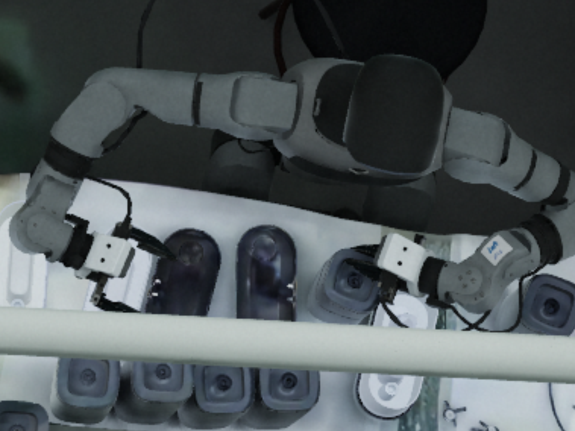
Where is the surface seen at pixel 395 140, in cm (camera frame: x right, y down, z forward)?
(12.5, -8.7, 269.1)

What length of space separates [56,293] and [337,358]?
1.098 meters

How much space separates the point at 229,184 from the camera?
3.271 meters

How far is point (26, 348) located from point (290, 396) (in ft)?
2.990

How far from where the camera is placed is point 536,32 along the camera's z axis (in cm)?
406.8

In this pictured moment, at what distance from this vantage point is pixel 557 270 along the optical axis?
3.214m

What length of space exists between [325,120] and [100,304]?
37.5cm

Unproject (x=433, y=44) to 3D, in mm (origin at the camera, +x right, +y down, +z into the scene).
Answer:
(223, -261, 3564)

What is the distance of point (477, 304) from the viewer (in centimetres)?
292.9

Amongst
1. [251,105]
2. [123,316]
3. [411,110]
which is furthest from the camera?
[251,105]

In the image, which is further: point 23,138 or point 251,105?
point 23,138

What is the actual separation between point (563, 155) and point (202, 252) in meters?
1.071

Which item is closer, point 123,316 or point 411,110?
point 123,316

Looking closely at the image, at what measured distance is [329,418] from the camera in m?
3.138

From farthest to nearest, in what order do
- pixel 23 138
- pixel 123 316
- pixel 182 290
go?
pixel 23 138 > pixel 182 290 > pixel 123 316

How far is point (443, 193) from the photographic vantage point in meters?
3.993

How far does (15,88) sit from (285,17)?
1.583 ft

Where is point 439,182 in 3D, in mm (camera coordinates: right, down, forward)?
(261, -56, 3996)

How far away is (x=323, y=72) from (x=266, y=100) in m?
0.080

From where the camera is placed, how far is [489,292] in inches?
115.18

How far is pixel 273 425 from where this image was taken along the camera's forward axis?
3072 millimetres

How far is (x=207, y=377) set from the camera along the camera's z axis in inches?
115.18

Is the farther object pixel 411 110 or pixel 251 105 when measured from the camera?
pixel 251 105
